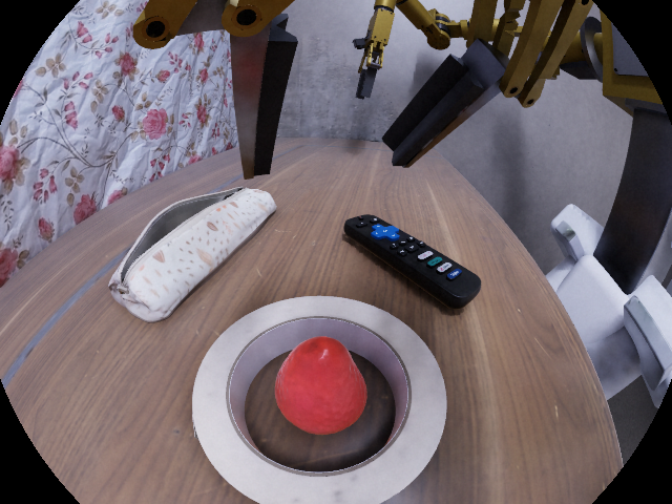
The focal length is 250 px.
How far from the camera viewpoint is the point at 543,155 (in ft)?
2.475

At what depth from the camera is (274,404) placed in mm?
107

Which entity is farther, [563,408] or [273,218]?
[273,218]

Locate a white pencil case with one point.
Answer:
(195, 247)

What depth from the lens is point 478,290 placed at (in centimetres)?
16.1

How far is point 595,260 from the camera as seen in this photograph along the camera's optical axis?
0.973 ft

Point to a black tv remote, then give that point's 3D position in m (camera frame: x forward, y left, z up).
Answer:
(427,276), at (0.170, -0.067, -0.018)

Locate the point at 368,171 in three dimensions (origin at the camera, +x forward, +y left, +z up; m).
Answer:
(0.485, -0.065, 0.164)

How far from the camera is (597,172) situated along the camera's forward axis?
26.45 inches

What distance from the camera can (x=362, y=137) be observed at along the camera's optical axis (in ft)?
3.074

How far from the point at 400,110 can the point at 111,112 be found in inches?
37.04

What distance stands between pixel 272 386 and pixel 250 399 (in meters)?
0.014

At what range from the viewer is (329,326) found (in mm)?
131

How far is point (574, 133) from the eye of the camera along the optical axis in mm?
642

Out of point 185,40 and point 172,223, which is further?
point 185,40

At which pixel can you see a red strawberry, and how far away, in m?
(308,381), 0.080 m

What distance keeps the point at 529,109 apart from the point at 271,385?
3.945 ft

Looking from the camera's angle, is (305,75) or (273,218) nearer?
(273,218)

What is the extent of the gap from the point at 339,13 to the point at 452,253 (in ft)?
3.455

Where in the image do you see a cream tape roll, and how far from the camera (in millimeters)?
[226, 373], 95 millimeters

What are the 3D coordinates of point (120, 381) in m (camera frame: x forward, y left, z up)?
(0.097, 0.135, -0.081)
